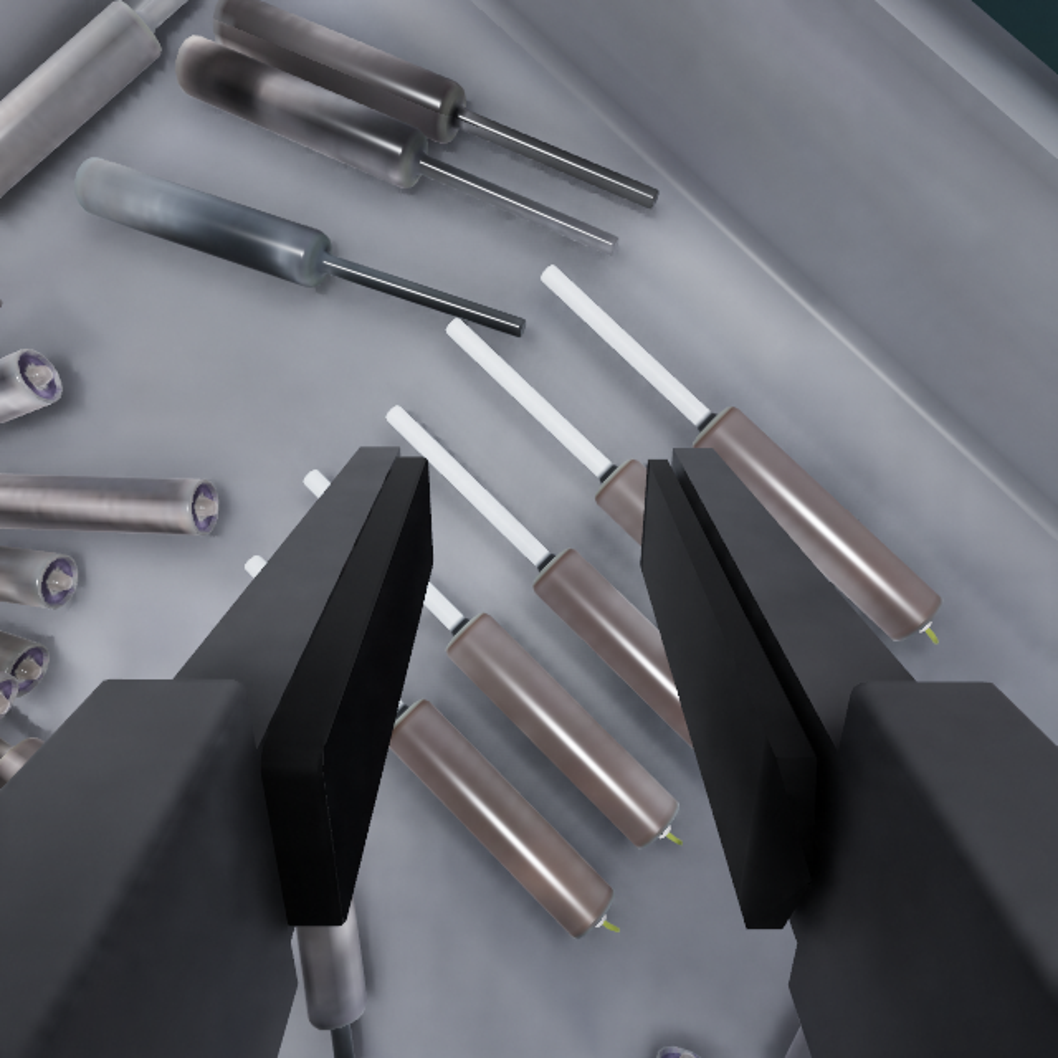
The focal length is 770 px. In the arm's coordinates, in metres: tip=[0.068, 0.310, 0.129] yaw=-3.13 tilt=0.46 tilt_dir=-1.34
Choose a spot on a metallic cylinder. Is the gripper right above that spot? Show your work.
Metallic cylinder: at (156, 197)
Going straight down, the gripper lands at: (567, 527)
Error right in the picture ≈ -0.074 m
Error up in the picture ≈ 0.061 m
Picture right, in the arm's axes = (cos(yaw), sin(yaw)) = (cos(-3.13), sin(-3.13)) = (-1.000, -0.012)
Picture up, in the arm's axes = (-sin(yaw), cos(yaw)) = (0.012, -1.000)
Move = error right * picture right + error up * picture up = -0.074 * (-1.000, -0.012) + 0.061 * (0.012, -1.000) = (0.075, -0.060) m
New position = tip + move = (0.068, 0.310) + (0.075, -0.060) = (0.143, 0.250) m
Distance to move = sqrt(0.075^2 + (-0.060)^2) = 0.096 m
Lined up (within 0.02 m)? 0.096 >= 0.02, so no
